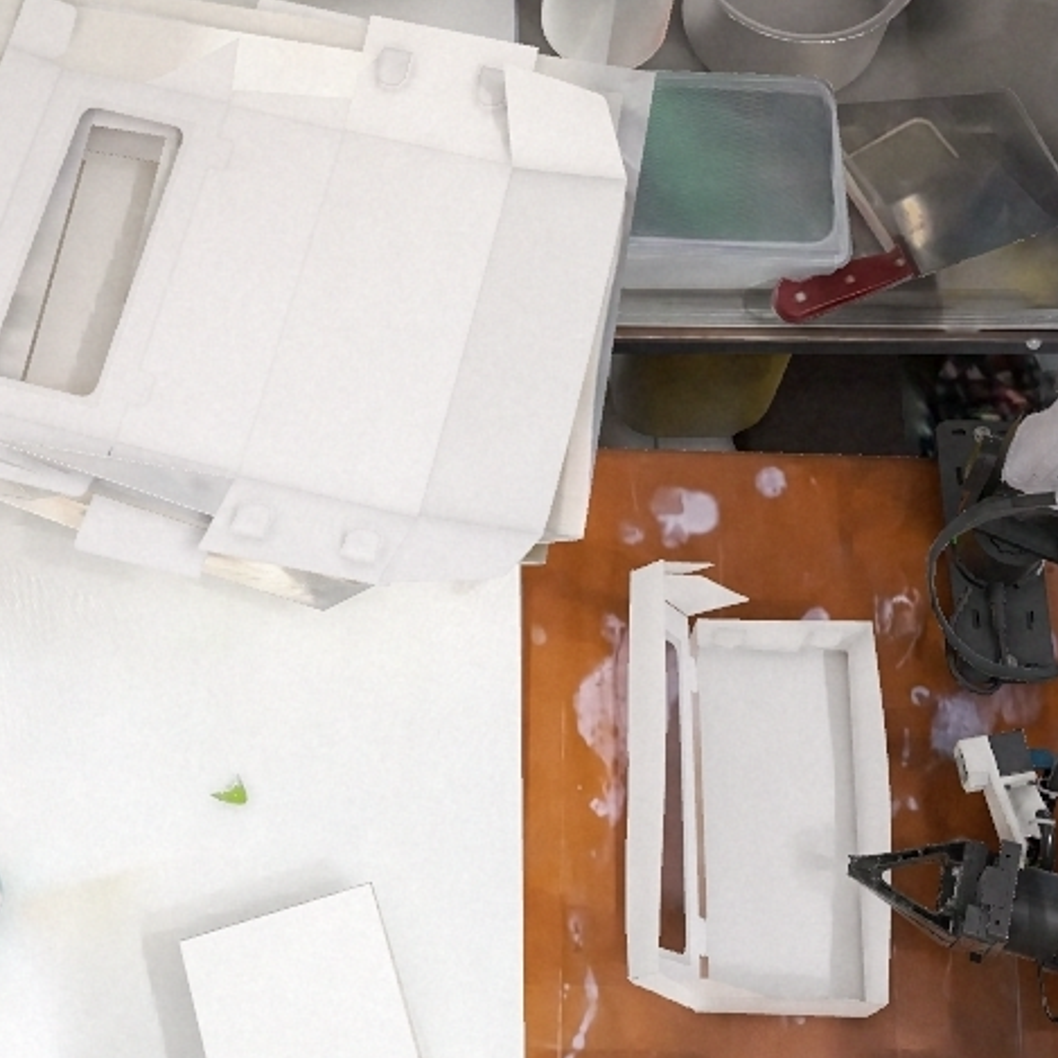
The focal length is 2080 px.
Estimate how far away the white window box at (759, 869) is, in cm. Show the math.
Actual span ~ 26.5 cm
Opposite edges: (759, 620), (759, 1012)
Span in the image = 1012 - 620 = 392 px
Depth = focal length * actual span / span in the image = 2080 * 26.5 / 392 = 140.6 cm
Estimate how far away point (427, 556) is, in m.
1.255
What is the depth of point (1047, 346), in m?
1.623
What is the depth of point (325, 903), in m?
1.222
